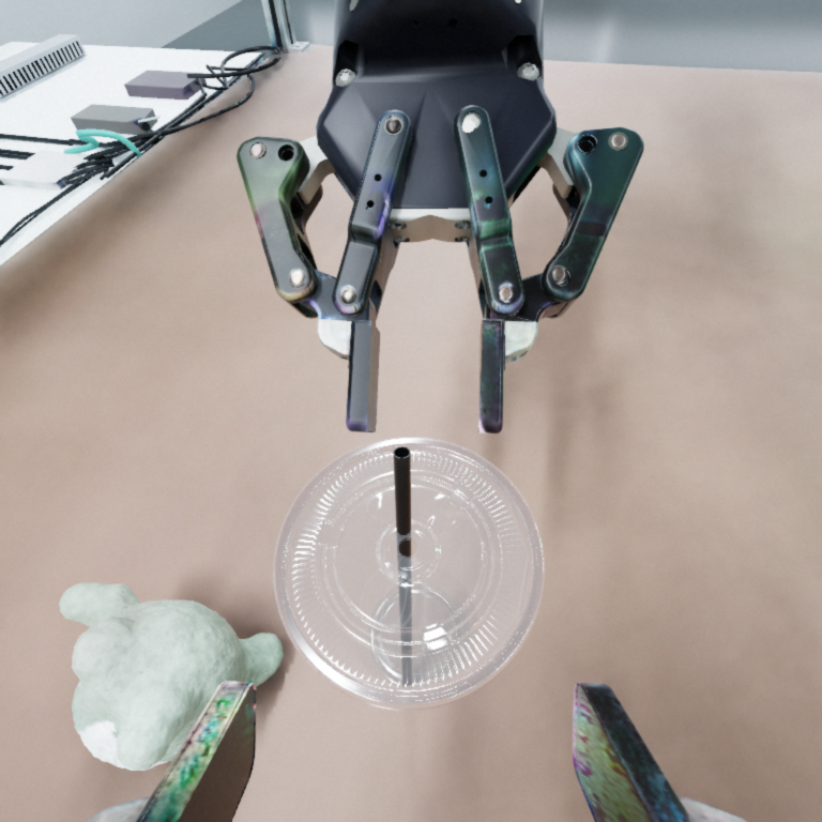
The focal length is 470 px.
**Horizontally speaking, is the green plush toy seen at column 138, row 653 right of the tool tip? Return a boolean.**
false

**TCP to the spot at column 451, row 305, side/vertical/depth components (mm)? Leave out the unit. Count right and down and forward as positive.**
(39, -148, 374)

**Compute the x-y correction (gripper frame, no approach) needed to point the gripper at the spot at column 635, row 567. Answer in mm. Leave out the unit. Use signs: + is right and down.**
(147, 49)

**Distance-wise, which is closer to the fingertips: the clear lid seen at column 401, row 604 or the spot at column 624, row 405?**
clear lid seen at column 401, row 604

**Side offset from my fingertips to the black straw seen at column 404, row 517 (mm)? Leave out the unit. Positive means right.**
-5

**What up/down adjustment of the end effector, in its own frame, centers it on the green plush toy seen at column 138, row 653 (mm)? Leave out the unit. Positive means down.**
47

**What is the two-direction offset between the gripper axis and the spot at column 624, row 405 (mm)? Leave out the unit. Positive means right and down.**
(177, -53)

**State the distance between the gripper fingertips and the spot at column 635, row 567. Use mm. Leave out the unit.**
246

